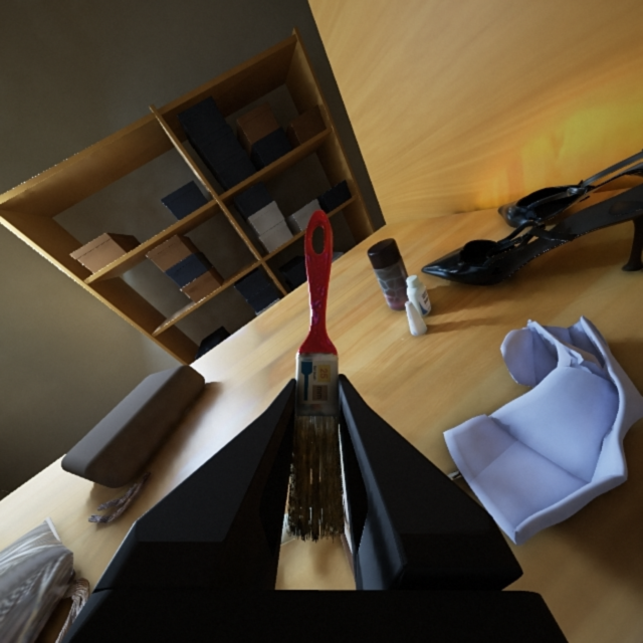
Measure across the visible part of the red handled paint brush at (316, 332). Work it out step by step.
Physical span ≈ 17.7 cm
Opposite edges: (316, 210), (316, 542)
Span in pixels = 542 - 210 = 332 px
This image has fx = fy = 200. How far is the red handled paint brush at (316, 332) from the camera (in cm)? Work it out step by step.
Distance = focal length × physical span / span in pixels = 200 × 17.7 / 332 = 10.7 cm
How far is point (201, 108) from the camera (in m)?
0.985
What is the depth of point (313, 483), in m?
0.093
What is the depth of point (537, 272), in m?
0.287
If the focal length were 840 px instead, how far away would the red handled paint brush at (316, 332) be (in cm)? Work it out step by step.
Distance = focal length × physical span / span in pixels = 840 × 17.7 / 332 = 44.8 cm
